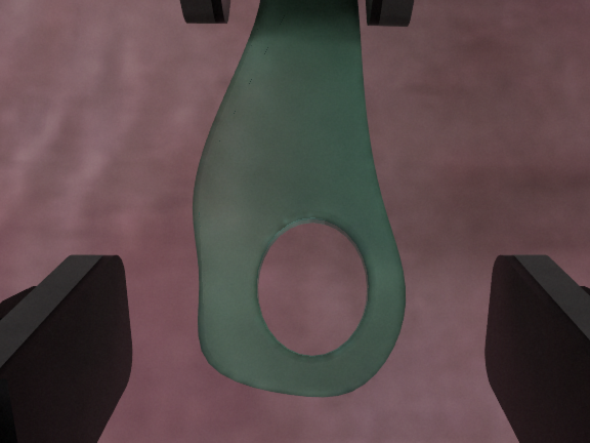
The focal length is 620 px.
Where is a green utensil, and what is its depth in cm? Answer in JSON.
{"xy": [311, 156], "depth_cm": 10.3}
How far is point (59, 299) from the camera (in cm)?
7.7
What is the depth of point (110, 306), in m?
0.090
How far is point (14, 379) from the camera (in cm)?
6.2
